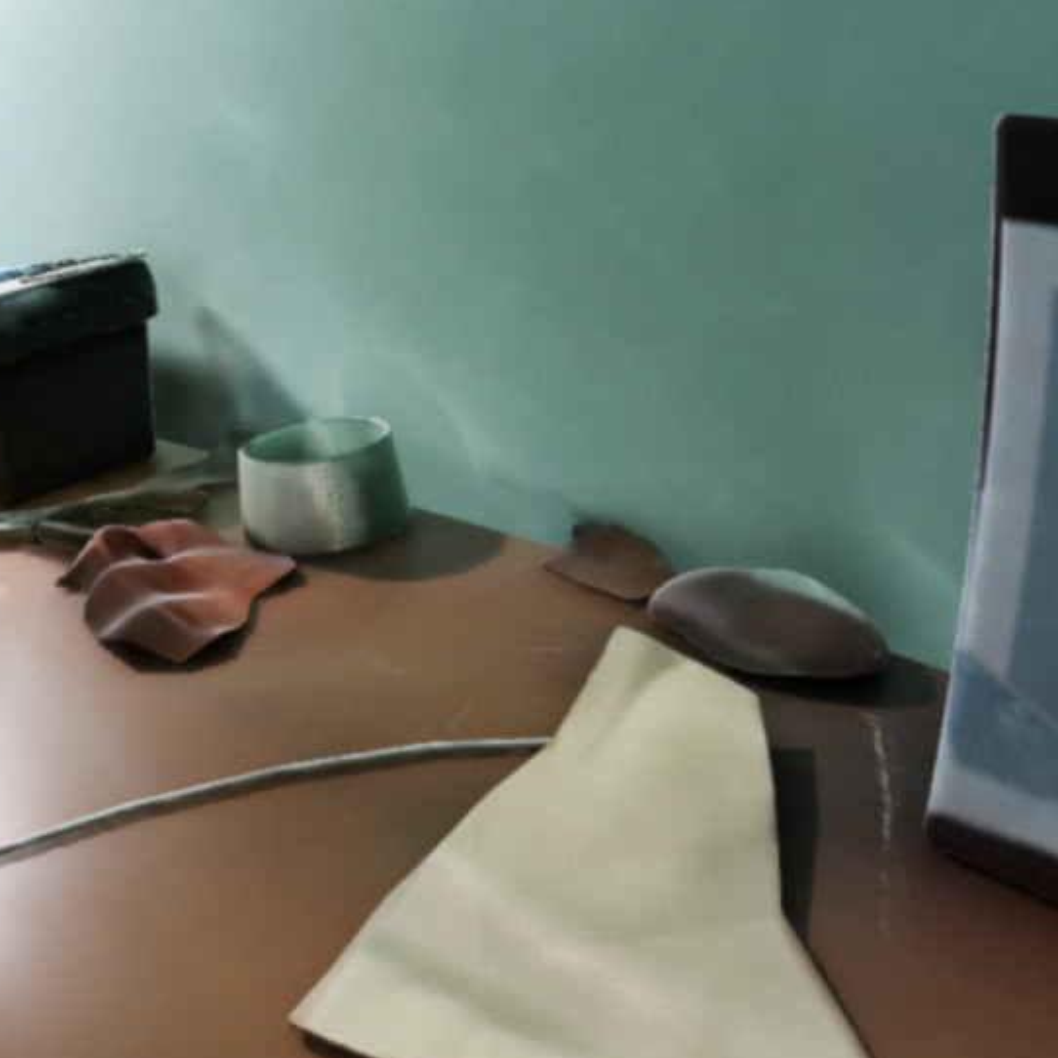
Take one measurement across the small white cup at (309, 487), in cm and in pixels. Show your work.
Actual size ≈ 5.8 cm
Edge pixels: (240, 499), (403, 472)
Size in the image = sqrt((403 - 240)^2 + (499 - 472)^2) = 165 px
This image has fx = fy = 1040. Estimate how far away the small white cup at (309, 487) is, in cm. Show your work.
Depth = focal length * actual size / size in the image = 1040 * 5.8 / 165 = 36.6 cm
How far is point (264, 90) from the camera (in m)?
0.36
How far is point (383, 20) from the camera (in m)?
0.30
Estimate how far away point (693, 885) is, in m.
0.18
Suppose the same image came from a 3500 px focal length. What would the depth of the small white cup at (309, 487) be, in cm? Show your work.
Depth = focal length * actual size / size in the image = 3500 * 5.8 / 165 = 123.0 cm
